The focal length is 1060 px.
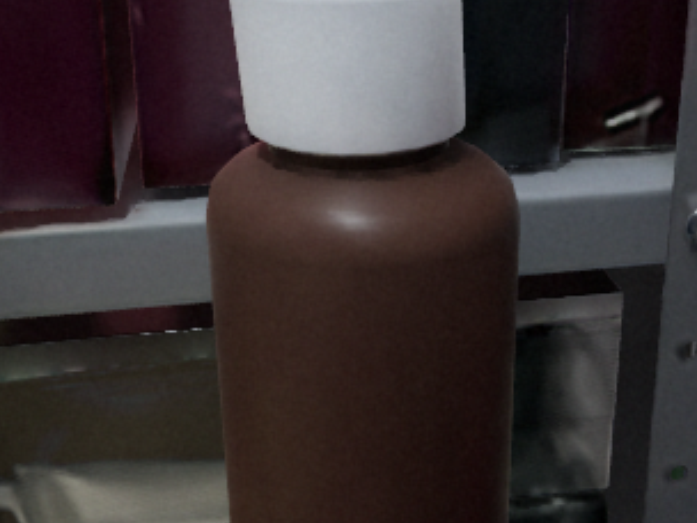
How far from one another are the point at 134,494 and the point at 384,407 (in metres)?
0.32

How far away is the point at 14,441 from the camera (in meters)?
0.39

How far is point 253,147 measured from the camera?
12.1 cm

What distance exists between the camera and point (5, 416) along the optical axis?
0.39m

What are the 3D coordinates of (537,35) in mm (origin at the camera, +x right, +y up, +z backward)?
(62, 73, -343)

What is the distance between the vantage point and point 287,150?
0.11 m

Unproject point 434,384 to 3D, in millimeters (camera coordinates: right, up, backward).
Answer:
(9, -13, -110)

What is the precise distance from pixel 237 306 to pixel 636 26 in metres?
0.28

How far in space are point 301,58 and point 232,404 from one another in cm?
4.0

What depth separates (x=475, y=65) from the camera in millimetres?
342

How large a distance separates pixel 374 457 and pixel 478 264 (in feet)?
0.07

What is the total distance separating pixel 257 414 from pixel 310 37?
4.1cm

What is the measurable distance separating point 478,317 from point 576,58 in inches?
10.50

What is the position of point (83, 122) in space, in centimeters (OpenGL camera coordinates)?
(-7.9, 4.2, -32.1)

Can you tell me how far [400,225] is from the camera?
0.344ft

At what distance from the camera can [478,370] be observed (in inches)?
4.44

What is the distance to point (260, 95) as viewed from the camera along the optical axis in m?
0.11

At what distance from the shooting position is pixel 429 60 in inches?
4.15
